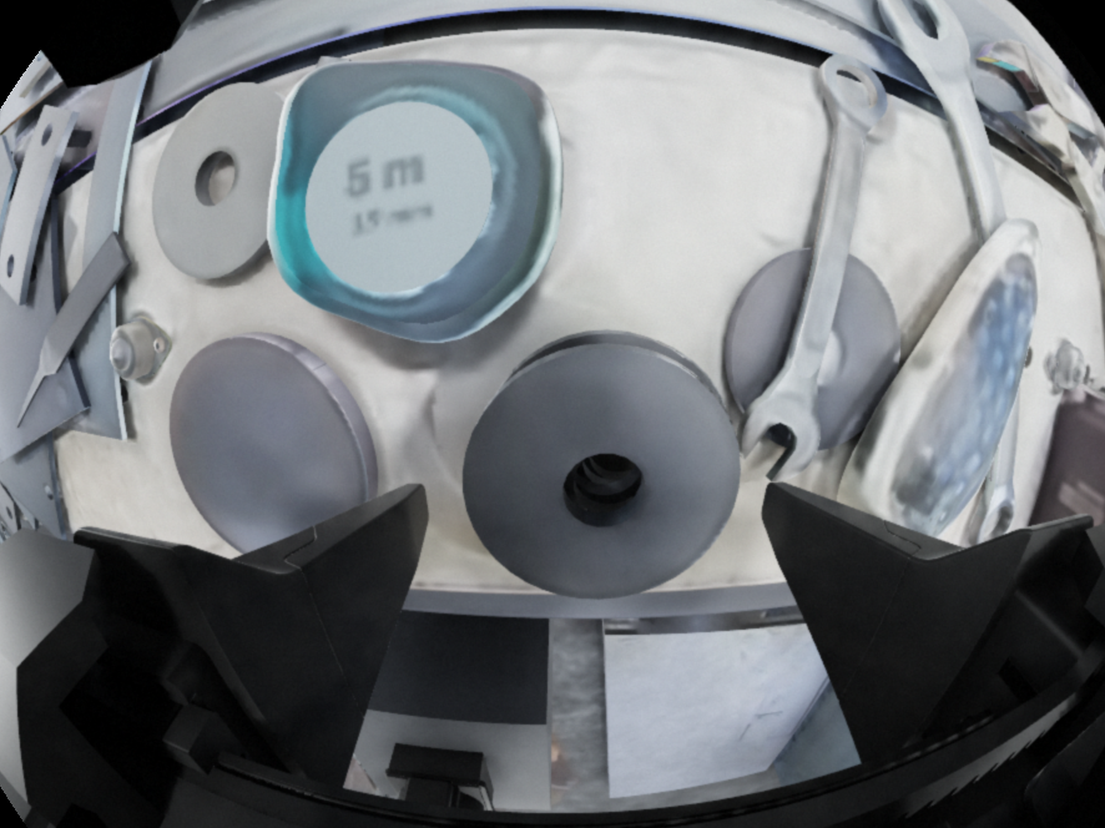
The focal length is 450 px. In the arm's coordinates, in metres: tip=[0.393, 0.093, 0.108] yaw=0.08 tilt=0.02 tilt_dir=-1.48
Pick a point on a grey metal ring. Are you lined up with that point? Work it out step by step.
Grey metal ring: pixel (654, 541)
Going straight down, the gripper lands at: (589, 437)
Gap right in the picture ≈ 0.016 m
Gap up in the picture ≈ -0.016 m
Picture right, in the arm's axes = (cos(yaw), sin(yaw)) = (cos(0.08), sin(0.08)) = (0.997, 0.080)
Picture up, in the arm's axes = (-sin(yaw), cos(yaw)) = (-0.080, 0.997)
Move = gap right · picture right + gap up · picture up = 0.016 · (0.997, 0.080) + (-0.016) · (-0.080, 0.997) = (0.017, -0.015) m
Goal = tip + move = (0.393, 0.093) + (0.017, -0.015) = (0.410, 0.078) m
Distance to move = √(0.017² + (-0.015)²) = 0.023 m
Lined up (within 0.02 m)? 0.023 ≥ 0.02, so no
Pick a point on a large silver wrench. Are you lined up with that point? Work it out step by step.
Large silver wrench: pixel (987, 193)
Going straight down, the gripper lands at: (589, 437)
Gap right in the picture ≈ 0.162 m
Gap up in the picture ≈ 0.111 m
Picture right, in the arm's axes = (cos(yaw), sin(yaw)) = (cos(0.08), sin(0.08)) = (0.997, 0.080)
Picture up, in the arm's axes = (-sin(yaw), cos(yaw)) = (-0.080, 0.997)
Move = gap right · picture right + gap up · picture up = 0.162 · (0.997, 0.080) + 0.111 · (-0.080, 0.997) = (0.153, 0.124) m
Goal = tip + move = (0.393, 0.093) + (0.153, 0.124) = (0.546, 0.217) m
Distance to move = √(0.153² + 0.124²) = 0.197 m
Lined up (within 0.02 m)? 0.197 ≥ 0.02, so no
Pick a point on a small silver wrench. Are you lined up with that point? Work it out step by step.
Small silver wrench: pixel (808, 348)
Going straight down, the gripper lands at: (589, 437)
Gap right in the picture ≈ 0.067 m
Gap up in the picture ≈ 0.037 m
Picture right, in the arm's axes = (cos(yaw), sin(yaw)) = (cos(0.08), sin(0.08)) = (0.997, 0.080)
Picture up, in the arm's axes = (-sin(yaw), cos(yaw)) = (-0.080, 0.997)
Move = gap right · picture right + gap up · picture up = 0.067 · (0.997, 0.080) + 0.037 · (-0.080, 0.997) = (0.064, 0.042) m
Goal = tip + move = (0.393, 0.093) + (0.064, 0.042) = (0.457, 0.135) m
Distance to move = √(0.064² + 0.042²) = 0.077 m
Lined up (within 0.02 m)? 0.077 ≥ 0.02, so no
